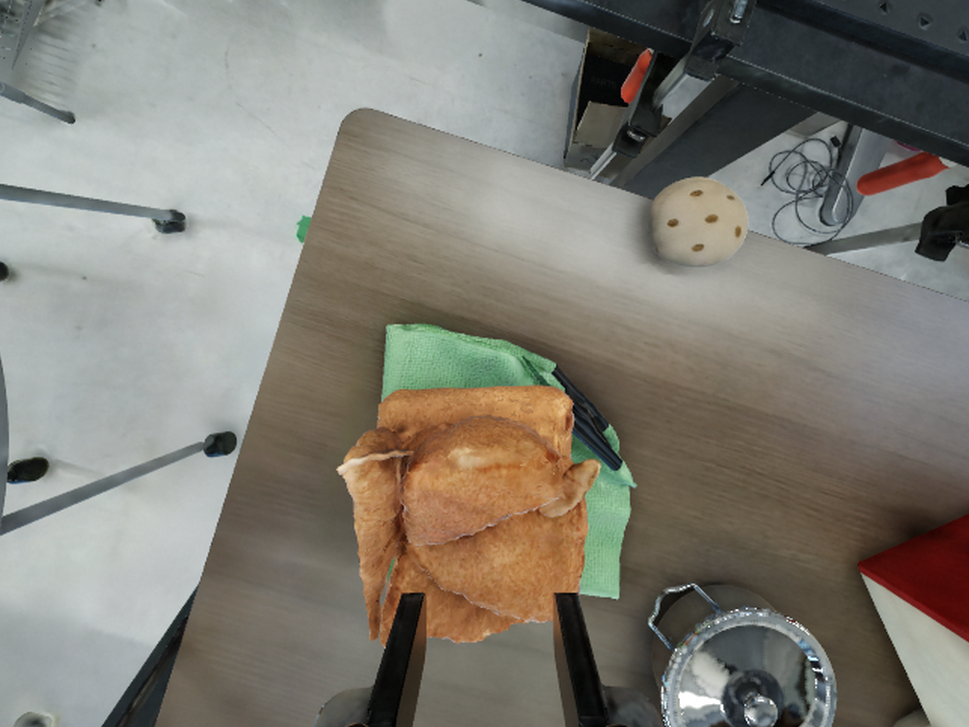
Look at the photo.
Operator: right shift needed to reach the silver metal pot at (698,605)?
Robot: yes
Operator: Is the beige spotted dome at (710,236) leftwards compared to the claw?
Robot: no
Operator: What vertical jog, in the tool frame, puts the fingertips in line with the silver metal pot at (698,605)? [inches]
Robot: Move the gripper 3.5 inches down.
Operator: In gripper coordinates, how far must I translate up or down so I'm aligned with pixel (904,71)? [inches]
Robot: The TCP, moving up or down in the gripper's frame to center on pixel (904,71), needs to go 9.3 inches up.
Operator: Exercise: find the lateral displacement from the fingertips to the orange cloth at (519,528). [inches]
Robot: Approximately 0.5 inches to the right.
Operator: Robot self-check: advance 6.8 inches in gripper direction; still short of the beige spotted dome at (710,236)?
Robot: no
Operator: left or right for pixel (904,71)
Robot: Right.
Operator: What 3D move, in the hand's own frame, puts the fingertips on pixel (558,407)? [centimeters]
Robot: It's 3.3 centimeters to the right, 4.4 centimeters up and 7.1 centimeters forward.
